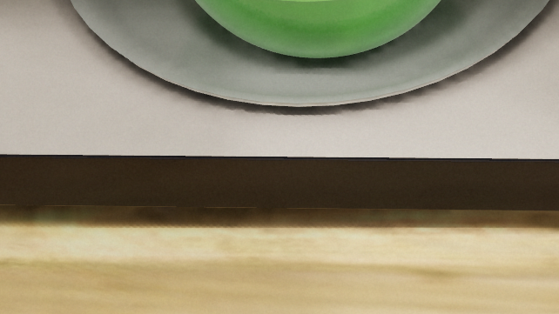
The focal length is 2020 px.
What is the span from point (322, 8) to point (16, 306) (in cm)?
19.5

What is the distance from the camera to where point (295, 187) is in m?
0.889

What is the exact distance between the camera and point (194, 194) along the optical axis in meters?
0.897

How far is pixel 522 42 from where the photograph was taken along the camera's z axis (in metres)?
0.918

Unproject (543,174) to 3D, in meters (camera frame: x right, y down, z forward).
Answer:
(0.114, 0.008, 0.872)

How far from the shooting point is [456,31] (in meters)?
0.921

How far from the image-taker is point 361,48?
0.892 metres

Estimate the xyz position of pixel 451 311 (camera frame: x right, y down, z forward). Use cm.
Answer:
(7.5, 6.8, 88.3)

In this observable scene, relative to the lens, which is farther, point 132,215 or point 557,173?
point 132,215

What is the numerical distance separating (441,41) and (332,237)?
10.2 cm

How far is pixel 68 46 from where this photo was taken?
3.070 feet

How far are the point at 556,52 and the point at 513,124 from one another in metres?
0.050

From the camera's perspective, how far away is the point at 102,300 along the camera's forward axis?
902 millimetres

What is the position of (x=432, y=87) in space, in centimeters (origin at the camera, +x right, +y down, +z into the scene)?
(6.8, -3.1, 90.1)

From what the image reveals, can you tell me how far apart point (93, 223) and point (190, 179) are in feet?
0.217

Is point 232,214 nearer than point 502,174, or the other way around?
point 502,174

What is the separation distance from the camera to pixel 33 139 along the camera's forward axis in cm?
89.4

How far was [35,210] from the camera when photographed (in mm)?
941

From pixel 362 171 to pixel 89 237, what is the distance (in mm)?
136

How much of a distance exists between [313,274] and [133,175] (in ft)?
0.301
